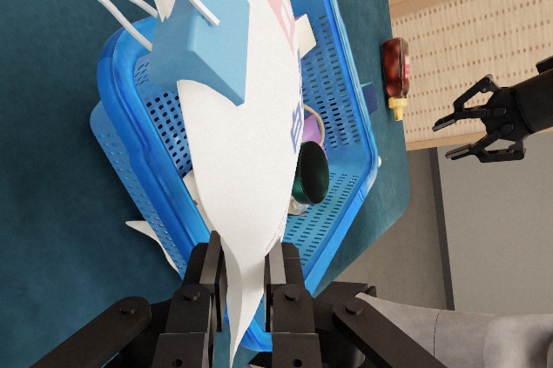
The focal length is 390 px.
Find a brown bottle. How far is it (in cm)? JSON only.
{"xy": [393, 56], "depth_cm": 86.1}
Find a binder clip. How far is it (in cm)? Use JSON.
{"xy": [220, 30], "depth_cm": 8.4}
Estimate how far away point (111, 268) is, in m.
0.33
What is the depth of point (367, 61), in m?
0.82
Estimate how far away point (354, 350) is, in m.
0.12
